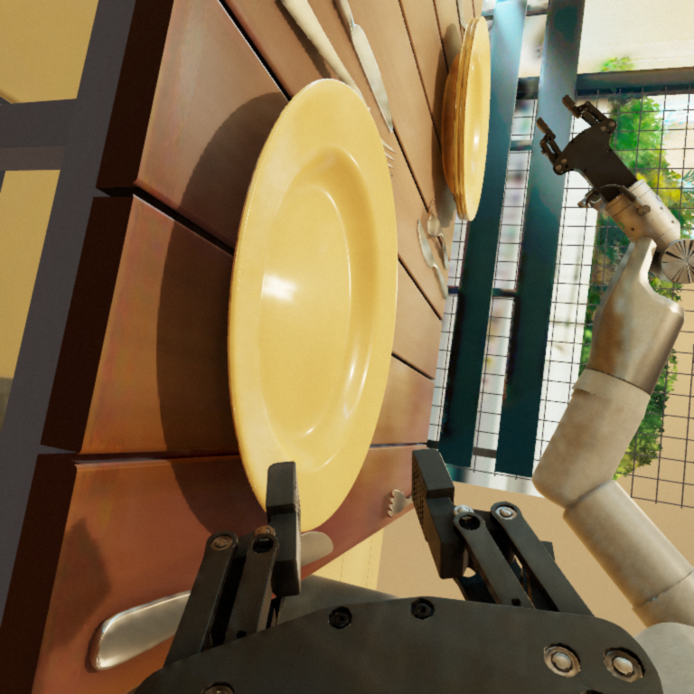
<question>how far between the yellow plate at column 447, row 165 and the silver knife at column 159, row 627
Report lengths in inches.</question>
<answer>approx 21.7 inches</answer>
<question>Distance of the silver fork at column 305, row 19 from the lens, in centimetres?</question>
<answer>Maybe 24.7 centimetres.</answer>
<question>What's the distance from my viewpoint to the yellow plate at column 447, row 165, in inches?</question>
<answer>23.8 inches from the camera.</answer>
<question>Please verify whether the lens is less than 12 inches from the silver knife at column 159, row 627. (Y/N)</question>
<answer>Y.</answer>
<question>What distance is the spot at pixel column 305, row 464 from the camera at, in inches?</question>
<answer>10.8 inches from the camera.</answer>
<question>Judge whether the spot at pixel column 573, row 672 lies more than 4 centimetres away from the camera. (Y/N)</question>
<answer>Y.</answer>
